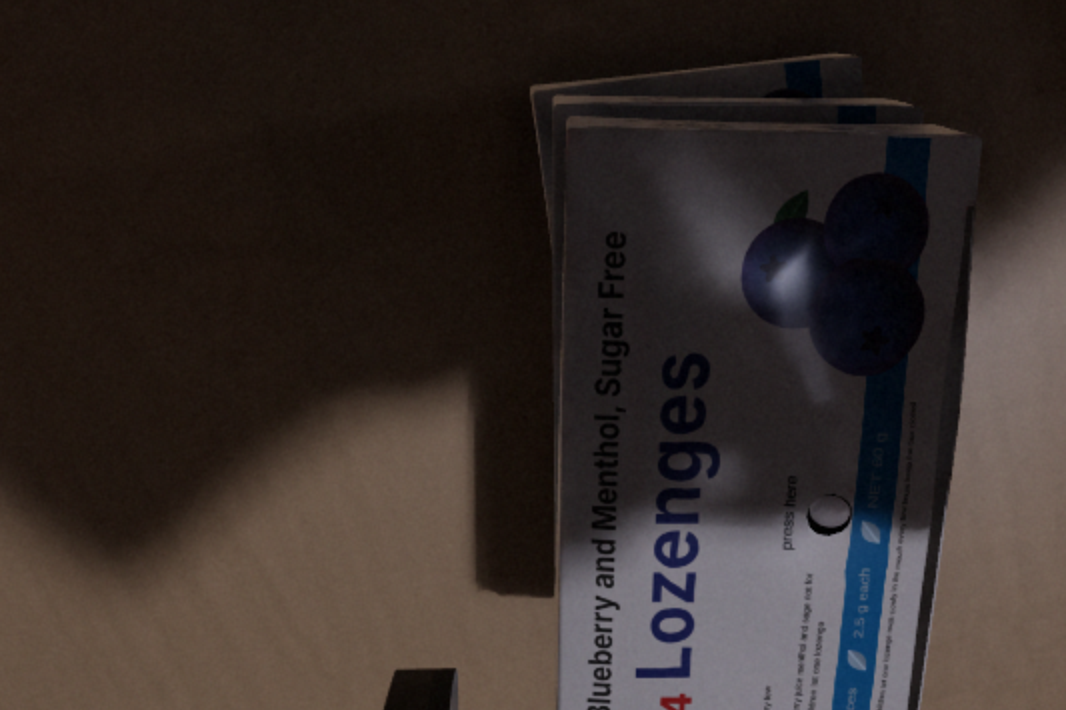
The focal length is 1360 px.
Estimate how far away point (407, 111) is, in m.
0.294
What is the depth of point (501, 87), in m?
0.292
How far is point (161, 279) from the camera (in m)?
0.306
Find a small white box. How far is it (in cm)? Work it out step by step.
Pixel: (799, 561)
Opposite edges: (558, 462), (951, 472)
Size in the image = √((951 − 558)² + (472 − 462)²) = 393 px
True size ≈ 6.8 cm
Depth = focal length × true size ÷ size in the image = 1360 × 6.8 ÷ 393 = 23.5 cm
